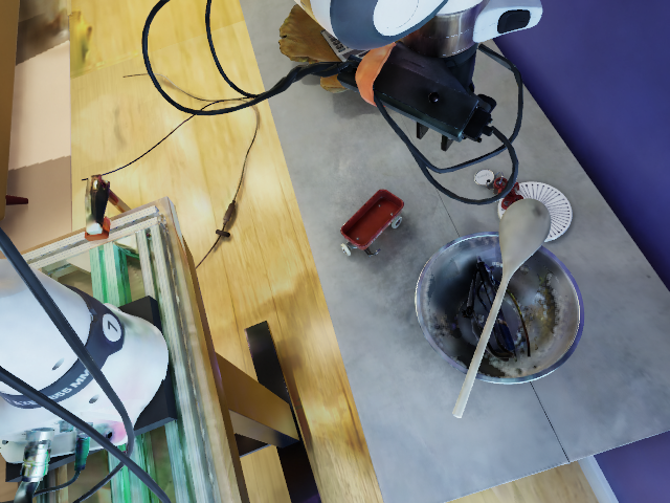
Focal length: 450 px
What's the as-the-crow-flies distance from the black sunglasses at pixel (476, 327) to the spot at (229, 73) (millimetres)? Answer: 1859
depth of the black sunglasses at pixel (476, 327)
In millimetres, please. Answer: 581
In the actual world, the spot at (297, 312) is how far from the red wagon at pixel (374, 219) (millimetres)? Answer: 848
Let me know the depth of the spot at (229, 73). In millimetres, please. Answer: 2065
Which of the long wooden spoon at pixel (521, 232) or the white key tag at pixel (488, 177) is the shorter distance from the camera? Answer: long wooden spoon
